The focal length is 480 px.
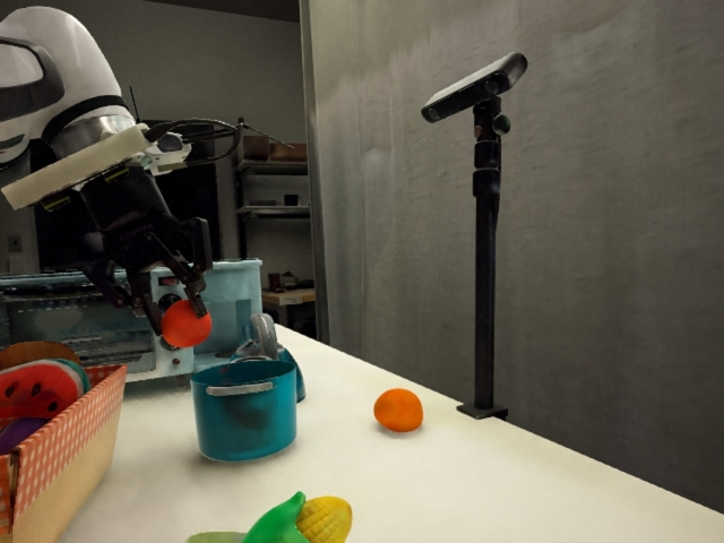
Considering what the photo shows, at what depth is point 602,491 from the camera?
39.0 cm

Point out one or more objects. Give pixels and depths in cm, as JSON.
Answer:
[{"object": "red toy fruit", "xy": [177, 329], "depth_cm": 51.4}, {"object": "teal pot", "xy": [259, 422], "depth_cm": 49.0}, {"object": "orange toy fruit", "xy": [397, 406], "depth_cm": 54.2}]

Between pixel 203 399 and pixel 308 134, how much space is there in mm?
2001

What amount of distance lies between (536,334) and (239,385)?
0.801 m

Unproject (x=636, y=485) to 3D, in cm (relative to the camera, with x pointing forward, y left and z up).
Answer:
(39.5, -22.4, -17.5)

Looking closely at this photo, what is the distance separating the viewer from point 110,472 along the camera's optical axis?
0.488 meters

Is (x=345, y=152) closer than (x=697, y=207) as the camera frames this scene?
No

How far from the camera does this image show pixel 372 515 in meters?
0.376

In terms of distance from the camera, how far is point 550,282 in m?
1.055

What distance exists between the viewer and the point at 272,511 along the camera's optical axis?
0.873 ft

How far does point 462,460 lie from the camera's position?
46.3 cm

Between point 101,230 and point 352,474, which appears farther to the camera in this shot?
point 101,230

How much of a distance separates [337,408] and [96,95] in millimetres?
462

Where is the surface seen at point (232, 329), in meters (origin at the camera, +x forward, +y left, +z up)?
(0.908, 0.243, -0.109)

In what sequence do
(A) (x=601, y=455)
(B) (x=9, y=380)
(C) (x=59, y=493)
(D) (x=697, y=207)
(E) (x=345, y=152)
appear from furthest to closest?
1. (E) (x=345, y=152)
2. (A) (x=601, y=455)
3. (D) (x=697, y=207)
4. (B) (x=9, y=380)
5. (C) (x=59, y=493)

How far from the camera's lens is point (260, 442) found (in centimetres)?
49.1

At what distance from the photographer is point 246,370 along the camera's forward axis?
59.1 centimetres

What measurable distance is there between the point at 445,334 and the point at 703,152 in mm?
778
